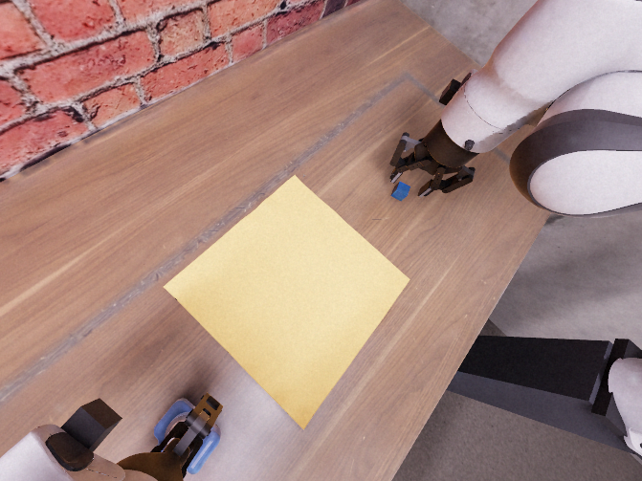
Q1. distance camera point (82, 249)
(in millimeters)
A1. About 404 millimetres.

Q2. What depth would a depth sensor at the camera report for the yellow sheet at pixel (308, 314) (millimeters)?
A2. About 452 millimetres.

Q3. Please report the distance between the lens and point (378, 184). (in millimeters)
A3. About 563 millimetres.

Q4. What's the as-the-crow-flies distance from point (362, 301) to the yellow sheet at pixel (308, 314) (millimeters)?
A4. About 98 millimetres.

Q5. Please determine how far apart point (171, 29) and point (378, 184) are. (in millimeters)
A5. About 458 millimetres.

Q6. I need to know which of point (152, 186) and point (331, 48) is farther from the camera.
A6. Point (331, 48).

